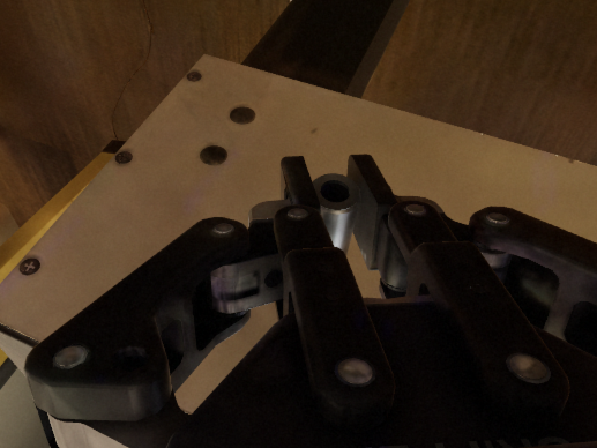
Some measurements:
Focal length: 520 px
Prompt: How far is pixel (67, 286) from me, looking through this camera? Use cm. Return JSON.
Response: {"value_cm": 31.7}

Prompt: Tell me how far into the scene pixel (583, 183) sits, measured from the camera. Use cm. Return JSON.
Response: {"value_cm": 40.4}

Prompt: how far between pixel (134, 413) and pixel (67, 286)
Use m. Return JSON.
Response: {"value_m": 0.263}

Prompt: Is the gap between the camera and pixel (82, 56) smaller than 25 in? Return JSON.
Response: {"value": false}

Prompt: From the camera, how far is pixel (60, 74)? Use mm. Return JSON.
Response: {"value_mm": 1472}

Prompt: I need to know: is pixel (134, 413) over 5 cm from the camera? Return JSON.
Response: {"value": true}

